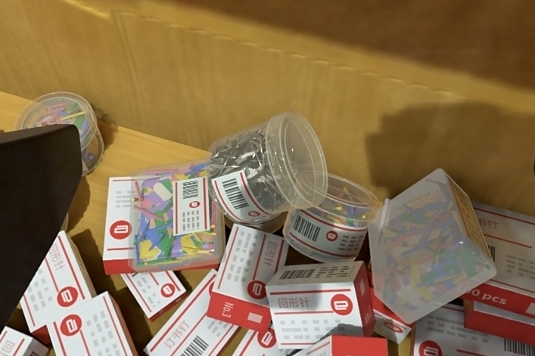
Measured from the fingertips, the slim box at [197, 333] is 271 mm away.
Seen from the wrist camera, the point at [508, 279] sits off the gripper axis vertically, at 143 mm down.
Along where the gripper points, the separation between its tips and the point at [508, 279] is 182 mm.
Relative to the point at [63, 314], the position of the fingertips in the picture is higher.
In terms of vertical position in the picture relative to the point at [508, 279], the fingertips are further up.
